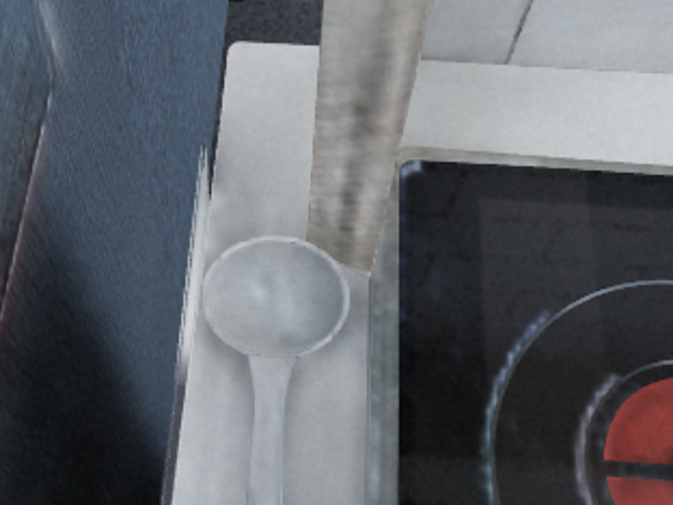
Input: What depth would a depth sensor at the camera report for the spot at column 669, row 374, in m? Reply in plain English.
Output: It's 0.240 metres away.
Input: Does the grey ladle at column 244, row 283 or the spot at column 266, row 22 sit farther from the camera? Reply in plain English.
Output: The spot at column 266, row 22 is further away.
Input: Estimate, in the real 3D scene, the distance from the spot at column 74, row 102 to the grey ladle at column 244, row 283. [m] Reply in plain English.
Output: Around 0.197 metres.
Input: The spot at column 533, row 188 is how far from the camera, in m? Reply in plain English.
Output: Close to 0.262 metres.
Input: Report the depth value at the spot at column 74, row 102. [m] Reply in plain English.
Output: 0.393 metres, roughly.
Input: Do you think the spot at column 551, row 111 or the spot at column 108, row 42 is closer to the camera? Reply in plain English.
Output: The spot at column 551, row 111 is the nearer one.
Input: Checking: how far is the spot at column 564, row 363 from my camera right now, in m? Reply in plain English.
Output: Depth: 0.239 metres.
Input: Straight-line distance, the spot at column 669, row 374 to the spot at column 564, row 363, in m? Reply in plain English.
Output: It comes to 0.028 metres.
